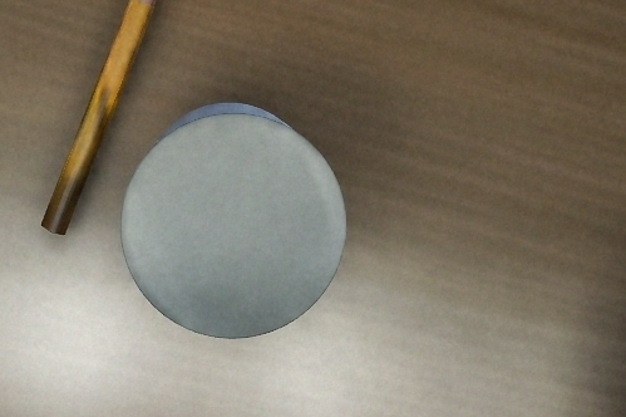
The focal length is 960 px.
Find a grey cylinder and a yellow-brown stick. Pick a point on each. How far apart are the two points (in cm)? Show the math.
Grey cylinder: pixel (244, 256), depth: about 18.5 cm
Yellow-brown stick: pixel (107, 84), depth: about 23.0 cm
Difference across the image: about 5.5 cm
Depth difference = 23.0 - 18.5 = 4.5 cm
Straight-line distance = sqrt(difference across the image^2 + depth difference^2) = sqrt(5.5^2 + 4.5^2) = 7.1 cm
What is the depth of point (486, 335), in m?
0.254
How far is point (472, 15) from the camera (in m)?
0.232
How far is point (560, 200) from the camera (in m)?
0.244
